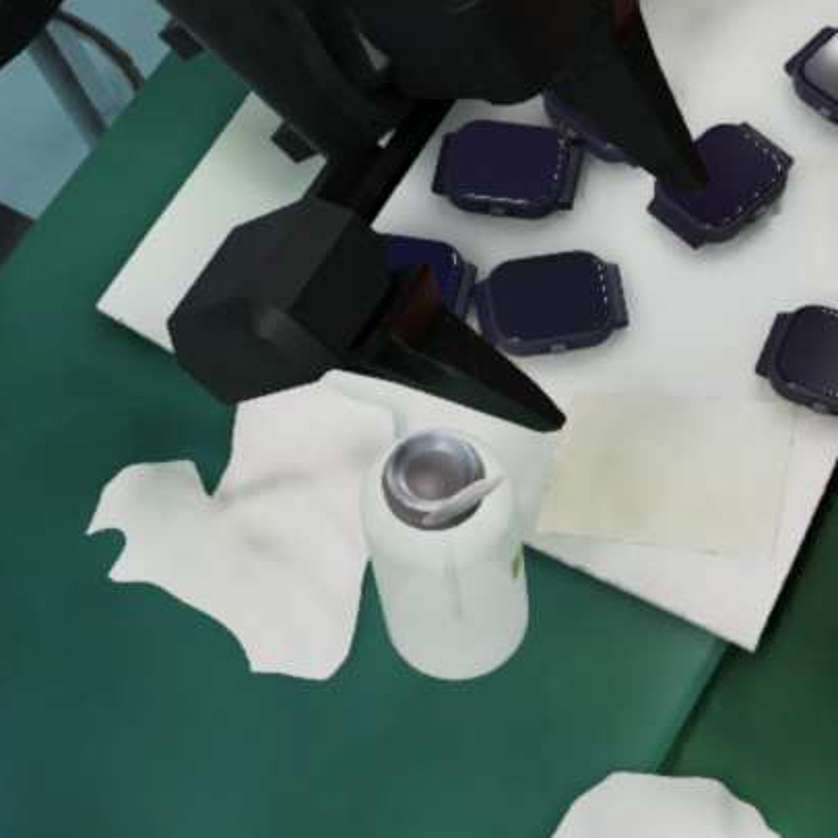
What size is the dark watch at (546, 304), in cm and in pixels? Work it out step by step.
Real size: about 6.1 cm
Endpoints: (476, 315), (623, 293)
Size in the image = sqrt((623 - 476)^2 + (315 - 293)^2) = 149 px
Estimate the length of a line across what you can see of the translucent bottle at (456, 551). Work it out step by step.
Real size: about 5.4 cm
Endpoints: (371, 563), (521, 543)
Size in the image = sqrt((521 - 371)^2 + (563 - 543)^2) = 151 px
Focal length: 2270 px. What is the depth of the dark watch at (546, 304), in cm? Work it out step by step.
Distance from the camera = focal length * real size / size in the image = 2270 * 6.1 / 149 = 92.9 cm
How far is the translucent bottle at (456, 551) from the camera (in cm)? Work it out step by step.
Distance from the camera = focal length * real size / size in the image = 2270 * 5.4 / 151 = 81.2 cm
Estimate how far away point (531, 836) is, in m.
0.848
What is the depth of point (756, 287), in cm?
95.2
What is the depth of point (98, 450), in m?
0.936
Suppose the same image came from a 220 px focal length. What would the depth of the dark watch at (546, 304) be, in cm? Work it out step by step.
Distance from the camera = focal length * real size / size in the image = 220 * 6.1 / 149 = 9.0 cm
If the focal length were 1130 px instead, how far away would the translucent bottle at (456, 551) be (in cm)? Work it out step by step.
Distance from the camera = focal length * real size / size in the image = 1130 * 5.4 / 151 = 40.4 cm
